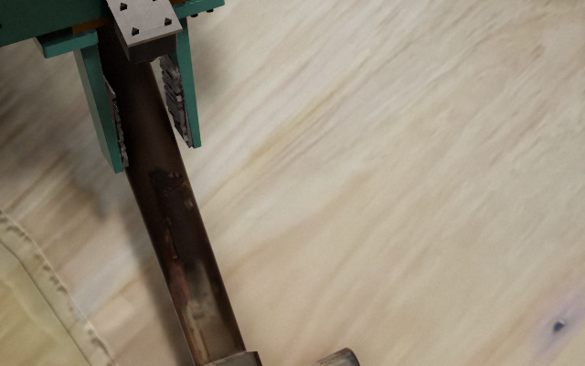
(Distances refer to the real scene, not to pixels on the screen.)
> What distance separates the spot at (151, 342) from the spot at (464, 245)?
Estimated: 16.8 centimetres.
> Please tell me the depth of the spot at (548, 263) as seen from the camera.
Estimated at 117.1 centimetres.
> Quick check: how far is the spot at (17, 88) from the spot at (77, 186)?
Best guess: 6.2 centimetres.
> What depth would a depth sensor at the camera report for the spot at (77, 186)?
It's 116.9 centimetres away.
